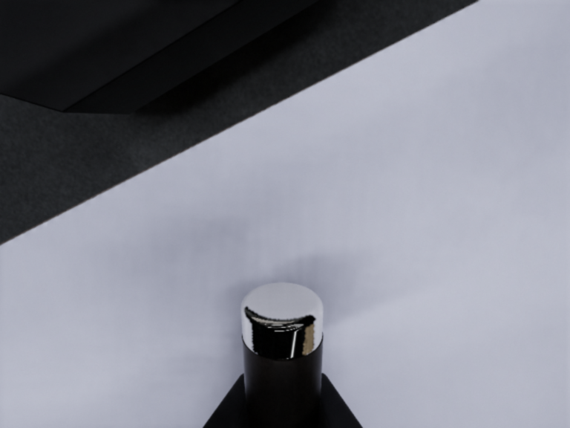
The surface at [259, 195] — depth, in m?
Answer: It's roughly 0.106 m from the lens.
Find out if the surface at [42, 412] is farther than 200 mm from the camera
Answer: no
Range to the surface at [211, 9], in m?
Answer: 0.432 m, roughly.
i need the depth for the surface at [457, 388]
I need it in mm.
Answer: Depth: 129 mm.
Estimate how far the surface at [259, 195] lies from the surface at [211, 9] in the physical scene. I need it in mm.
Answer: The distance is about 423 mm.
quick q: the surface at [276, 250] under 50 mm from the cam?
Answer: no
